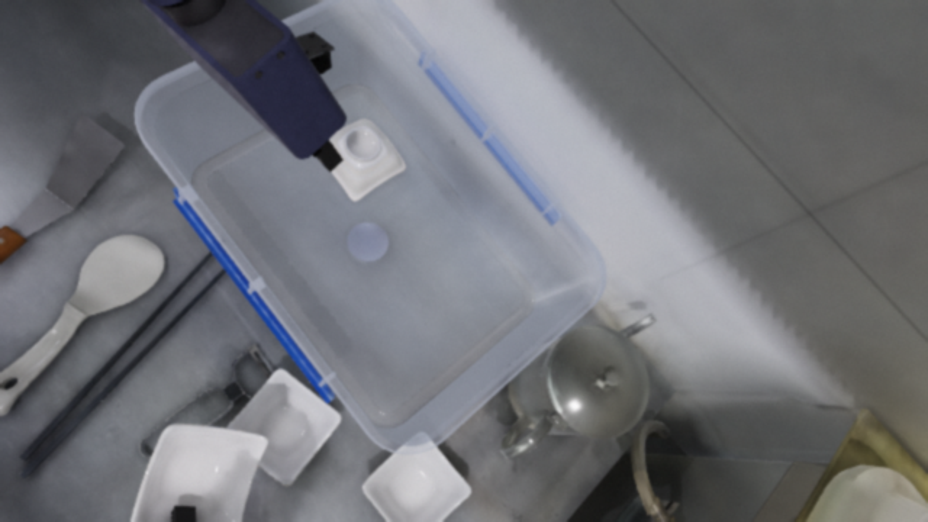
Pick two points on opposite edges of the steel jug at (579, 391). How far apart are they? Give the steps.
Actual size ~ 9.8 cm
Edge pixels: (567, 333), (590, 437)
Size in pixels = sqrt((590 - 567)**2 + (437 - 333)**2) = 107 px
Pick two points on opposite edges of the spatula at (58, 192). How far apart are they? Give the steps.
Actual size ~ 14.4 cm
Edge pixels: (20, 247), (104, 129)
Size in pixels = sqrt((104 - 20)**2 + (247 - 129)**2) = 145 px
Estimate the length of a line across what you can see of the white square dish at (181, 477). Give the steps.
Actual size ~ 8.2 cm
Edge pixels: (146, 468), (250, 487)
Size in pixels = sqrt((250 - 146)**2 + (487 - 468)**2) = 106 px
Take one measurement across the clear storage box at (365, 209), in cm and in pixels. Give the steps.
Actual size ~ 30.0 cm
Edge pixels: (247, 300), (488, 116)
Size in pixels = sqrt((488 - 247)**2 + (300 - 116)**2) = 303 px
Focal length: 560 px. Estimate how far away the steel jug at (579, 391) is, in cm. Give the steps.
Distance from the camera = focal length * actual size / size in pixels = 560 * 9.8 / 107 = 51.3 cm
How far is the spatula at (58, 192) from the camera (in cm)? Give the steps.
Distance from the camera = focal length * actual size / size in pixels = 560 * 14.4 / 145 = 55.6 cm
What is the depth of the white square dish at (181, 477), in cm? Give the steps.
Distance from the camera = focal length * actual size / size in pixels = 560 * 8.2 / 106 = 43.3 cm
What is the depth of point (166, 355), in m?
0.57
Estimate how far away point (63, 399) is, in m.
0.54
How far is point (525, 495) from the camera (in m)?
0.62
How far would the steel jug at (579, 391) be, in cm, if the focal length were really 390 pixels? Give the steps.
Distance from the camera = focal length * actual size / size in pixels = 390 * 9.8 / 107 = 35.7 cm
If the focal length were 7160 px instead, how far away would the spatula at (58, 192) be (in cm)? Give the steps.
Distance from the camera = focal length * actual size / size in pixels = 7160 * 14.4 / 145 = 711.1 cm
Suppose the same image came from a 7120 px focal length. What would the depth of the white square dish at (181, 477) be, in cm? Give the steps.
Distance from the camera = focal length * actual size / size in pixels = 7120 * 8.2 / 106 = 550.8 cm
